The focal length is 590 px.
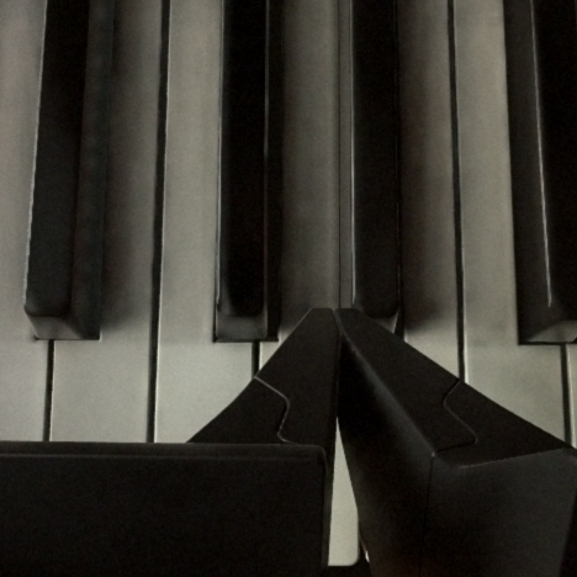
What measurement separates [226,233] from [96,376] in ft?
0.147

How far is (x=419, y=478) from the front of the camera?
65mm

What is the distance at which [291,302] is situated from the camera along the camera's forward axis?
0.139 meters

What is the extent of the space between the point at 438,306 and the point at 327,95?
0.186 ft

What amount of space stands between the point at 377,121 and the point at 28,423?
10.3 cm

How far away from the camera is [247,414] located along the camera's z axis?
0.221ft

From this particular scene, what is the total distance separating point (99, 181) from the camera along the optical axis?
0.459 ft

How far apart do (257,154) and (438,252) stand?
0.049 m

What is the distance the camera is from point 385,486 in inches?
3.06

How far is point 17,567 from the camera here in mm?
40

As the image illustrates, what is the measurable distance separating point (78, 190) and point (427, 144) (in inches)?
3.22

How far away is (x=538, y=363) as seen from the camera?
14.1cm

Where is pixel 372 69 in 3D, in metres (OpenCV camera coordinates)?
(0.019, -0.049, 0.128)

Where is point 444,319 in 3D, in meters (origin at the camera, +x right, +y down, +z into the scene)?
(0.036, 0.007, 0.140)

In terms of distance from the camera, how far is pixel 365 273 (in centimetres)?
12.7

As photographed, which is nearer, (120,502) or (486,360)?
(120,502)

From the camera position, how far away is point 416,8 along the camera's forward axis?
0.141 meters

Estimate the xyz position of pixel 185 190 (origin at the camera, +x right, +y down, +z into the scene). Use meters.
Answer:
(-0.025, -0.023, 0.138)

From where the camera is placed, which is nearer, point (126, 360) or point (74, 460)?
point (74, 460)

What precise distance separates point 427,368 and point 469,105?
85 millimetres

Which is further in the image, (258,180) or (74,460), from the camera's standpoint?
(258,180)
